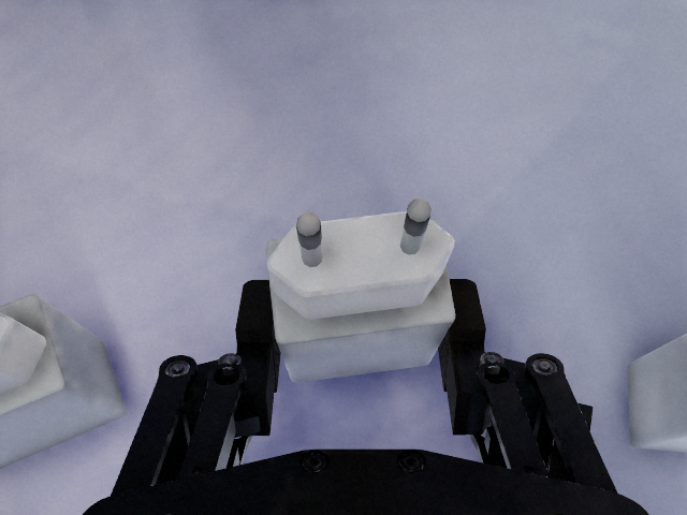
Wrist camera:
The point at (165,196) or the white plug at (368,308), farther from camera?
point at (165,196)

Compared with the point at (462,147), is the point at (459,482) farther from the camera?
No.

Give an estimate of the distance between the point at (462,147) and the white plug at (368,308). (Unit: inches) Digits only.
3.7

Determine whether the point at (506,237) is positioned at a distance of less than 20 inches from the camera.
Yes.

how far apart the point at (165,196) and the point at (154,261)
(Unit: inches) Digits only.
0.8

What is the depth value of the point at (135,491) (inches)? Digits only.
4.9

What's the z-distance of the point at (154,261) from the camera (inches)? Digits only.
8.6

How much distance lies between the point at (135,491) and the point at (459,482), point to point (inches)? Digits only.
2.1

